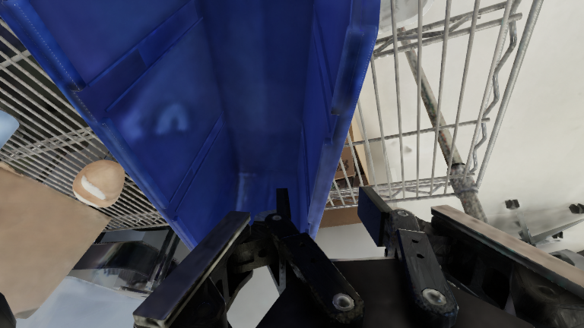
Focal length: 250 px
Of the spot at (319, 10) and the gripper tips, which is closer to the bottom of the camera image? The gripper tips are nearer the bottom of the camera image than the spot at (319, 10).
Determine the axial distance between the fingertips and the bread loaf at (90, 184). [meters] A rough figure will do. 0.21 m ahead.
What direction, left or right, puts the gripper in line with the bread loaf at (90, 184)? Easy: left.
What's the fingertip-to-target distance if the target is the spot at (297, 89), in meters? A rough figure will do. That's about 0.14 m.
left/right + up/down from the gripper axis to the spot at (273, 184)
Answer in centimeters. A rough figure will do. Move the gripper 4 cm left and 6 cm down.
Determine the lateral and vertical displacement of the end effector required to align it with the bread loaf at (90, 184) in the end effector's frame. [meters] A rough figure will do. It's 0.31 m left and 0.07 m down.
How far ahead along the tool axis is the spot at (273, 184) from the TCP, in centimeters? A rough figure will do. It's 19 cm.
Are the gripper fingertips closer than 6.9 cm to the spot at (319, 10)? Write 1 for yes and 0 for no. 0
